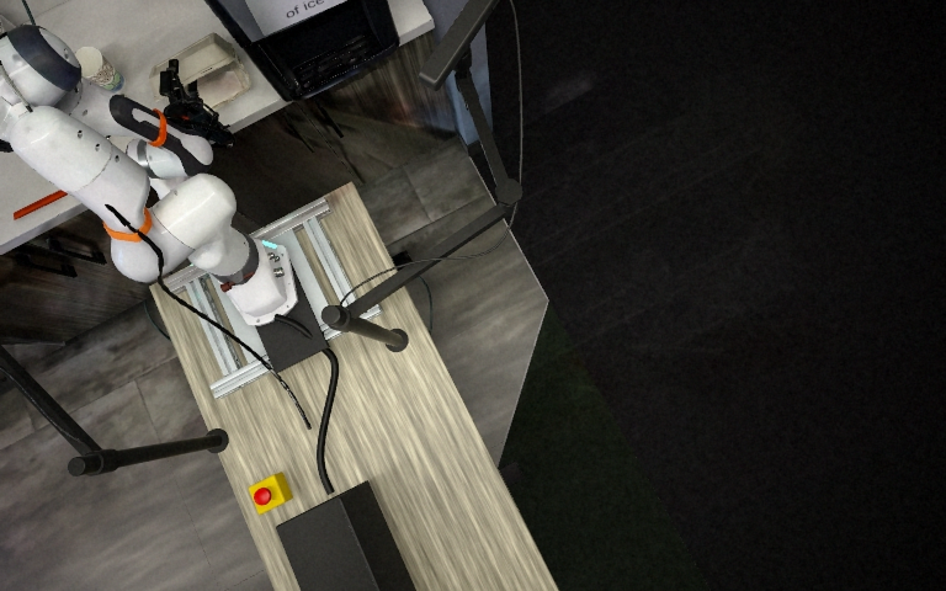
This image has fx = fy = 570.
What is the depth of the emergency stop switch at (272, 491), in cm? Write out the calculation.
Real span ≈ 8.8 cm
Edge pixels: (254, 501), (288, 484)
Span in the image = √((288 - 254)² + (501 - 484)²) = 38 px
Depth = focal length × real span / span in the image = 570 × 8.8 / 38 = 132.0 cm
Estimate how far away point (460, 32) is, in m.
0.861
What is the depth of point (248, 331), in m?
1.417
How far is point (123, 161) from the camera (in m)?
0.950
